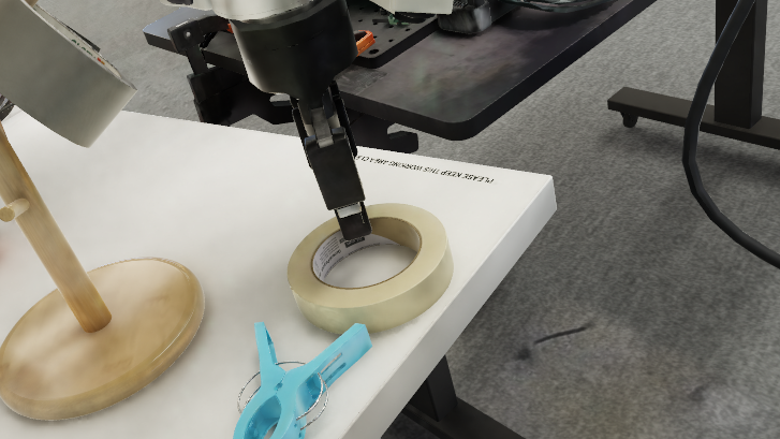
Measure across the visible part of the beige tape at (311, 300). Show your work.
Physical size ≈ 11.2 cm
Edges: (294, 296), (449, 243)
Size in pixels = sqrt((449 - 294)^2 + (296 - 243)^2) = 164 px
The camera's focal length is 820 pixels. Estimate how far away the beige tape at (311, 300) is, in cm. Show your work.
Depth = focal length * physical size / size in pixels = 820 * 11.2 / 164 = 56.0 cm
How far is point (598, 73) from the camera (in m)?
2.24
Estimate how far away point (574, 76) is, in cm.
225.7
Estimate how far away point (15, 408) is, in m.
0.57
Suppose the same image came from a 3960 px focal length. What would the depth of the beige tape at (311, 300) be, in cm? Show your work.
Depth = focal length * physical size / size in pixels = 3960 * 11.2 / 164 = 270.4 cm
